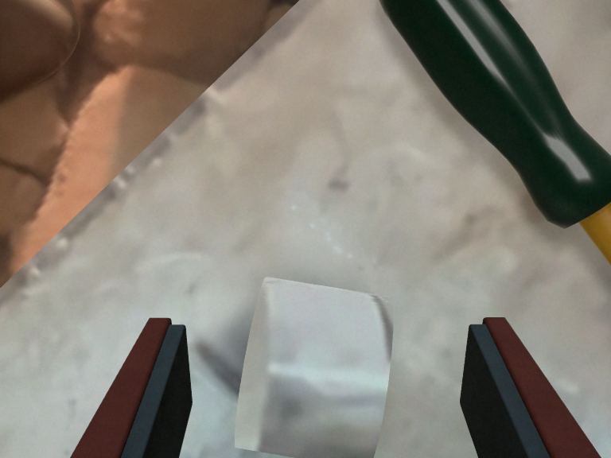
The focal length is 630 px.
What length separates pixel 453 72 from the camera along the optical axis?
184 millimetres

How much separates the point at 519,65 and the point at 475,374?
0.323 feet

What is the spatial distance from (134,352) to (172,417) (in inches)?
0.52

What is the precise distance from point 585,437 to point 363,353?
6.4 cm

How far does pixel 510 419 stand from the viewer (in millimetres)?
97

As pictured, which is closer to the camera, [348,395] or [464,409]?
[464,409]

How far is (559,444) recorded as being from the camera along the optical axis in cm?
9.1

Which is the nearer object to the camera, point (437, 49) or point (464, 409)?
point (464, 409)

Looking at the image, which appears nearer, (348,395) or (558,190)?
(348,395)

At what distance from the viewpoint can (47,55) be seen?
544 mm

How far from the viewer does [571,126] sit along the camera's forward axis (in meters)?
0.177

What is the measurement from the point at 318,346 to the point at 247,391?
0.065ft

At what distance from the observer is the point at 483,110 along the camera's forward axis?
0.599ft

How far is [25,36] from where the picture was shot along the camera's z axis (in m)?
0.513

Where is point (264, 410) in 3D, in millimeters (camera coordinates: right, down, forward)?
(-10, 43, 149)

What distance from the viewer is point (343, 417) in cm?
14.8

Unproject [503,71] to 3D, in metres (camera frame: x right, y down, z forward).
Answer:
(0.055, -0.044, 0.177)

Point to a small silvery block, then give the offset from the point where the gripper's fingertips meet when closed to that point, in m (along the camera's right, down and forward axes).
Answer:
[296, 336], offset (-0.006, 0.000, 0.022)
